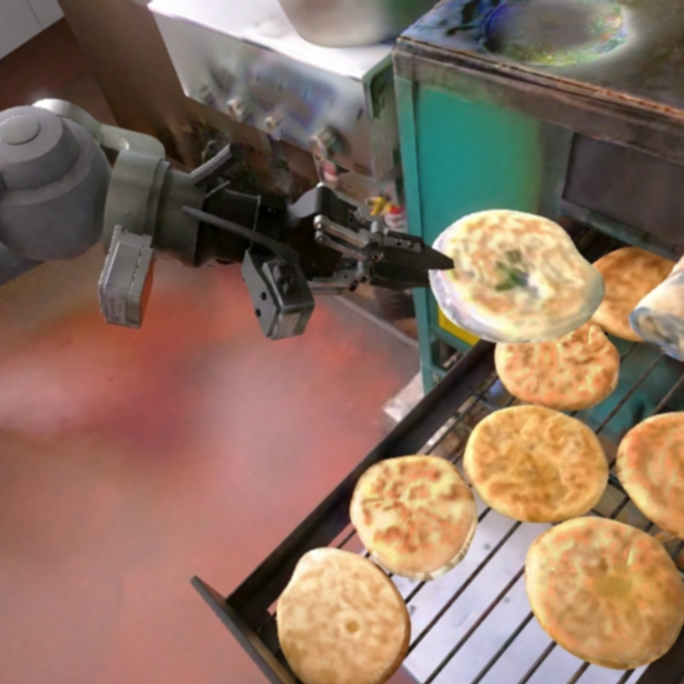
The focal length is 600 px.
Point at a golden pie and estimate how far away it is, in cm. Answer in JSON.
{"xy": [535, 471], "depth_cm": 55.1}
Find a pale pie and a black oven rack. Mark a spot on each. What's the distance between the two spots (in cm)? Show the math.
Pale pie: at (543, 301), depth ≈ 43.1 cm
Black oven rack: at (270, 577), depth ≈ 58.6 cm
Gap in the image plane ≈ 31.8 cm
Depth gap = 58.6 - 43.1 = 15.5 cm
Straight-line distance = √(gap in the image plane² + depth gap²) = √(31.8² + 15.5²) = 35.4 cm
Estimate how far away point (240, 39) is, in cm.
103.2
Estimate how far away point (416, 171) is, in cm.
76.2
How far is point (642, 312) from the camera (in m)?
0.478
